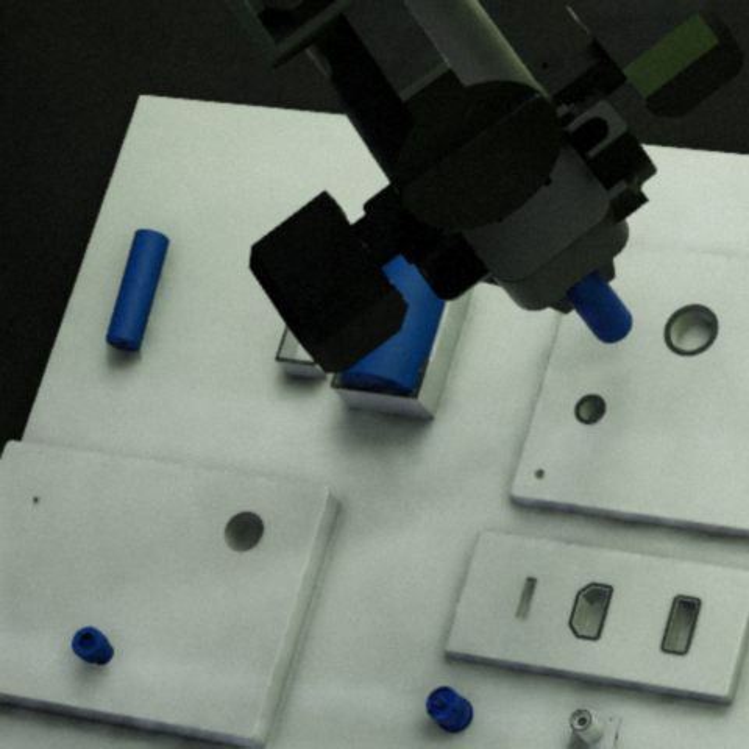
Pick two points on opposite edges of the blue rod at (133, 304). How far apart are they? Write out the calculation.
True size ≈ 5.1 cm
Endpoints: (121, 349), (153, 231)
Apparent size = sqrt((153 - 121)^2 + (349 - 231)^2) = 122 px
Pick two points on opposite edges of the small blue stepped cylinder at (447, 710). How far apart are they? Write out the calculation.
True size ≈ 1.4 cm
Endpoints: (436, 722), (463, 695)
Apparent size = sqrt((463 - 436)^2 + (722 - 695)^2) = 38 px
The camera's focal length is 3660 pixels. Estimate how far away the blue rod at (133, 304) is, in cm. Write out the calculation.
Depth = focal length * true size / apparent size = 3660 * 5.1 / 122 = 153.0 cm
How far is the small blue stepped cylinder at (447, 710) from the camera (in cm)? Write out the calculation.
Depth = focal length * true size / apparent size = 3660 * 1.4 / 38 = 134.8 cm
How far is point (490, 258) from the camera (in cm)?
123.4
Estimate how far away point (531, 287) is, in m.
1.237
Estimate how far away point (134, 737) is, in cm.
143.0
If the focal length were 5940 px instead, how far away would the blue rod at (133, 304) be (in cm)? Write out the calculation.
Depth = focal length * true size / apparent size = 5940 * 5.1 / 122 = 248.3 cm
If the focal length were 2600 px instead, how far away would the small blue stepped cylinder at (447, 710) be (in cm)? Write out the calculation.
Depth = focal length * true size / apparent size = 2600 * 1.4 / 38 = 95.8 cm
